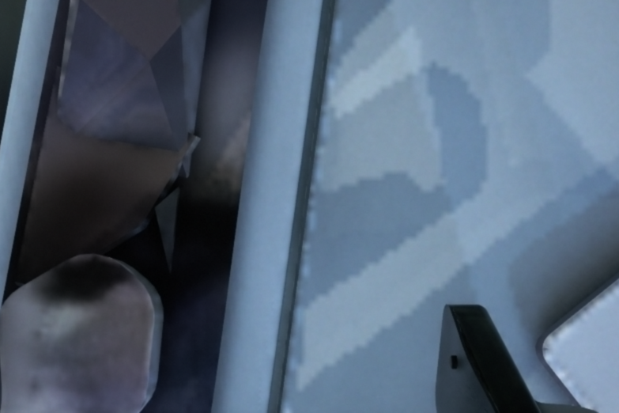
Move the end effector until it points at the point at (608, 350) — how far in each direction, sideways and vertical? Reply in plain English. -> I'd say 10.1 cm to the right and 4.3 cm down.
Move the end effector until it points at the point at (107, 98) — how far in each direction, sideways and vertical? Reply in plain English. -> I'd say 2.7 cm to the left and 1.9 cm up.
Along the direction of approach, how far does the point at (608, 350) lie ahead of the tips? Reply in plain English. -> About 6.0 cm along the axis.
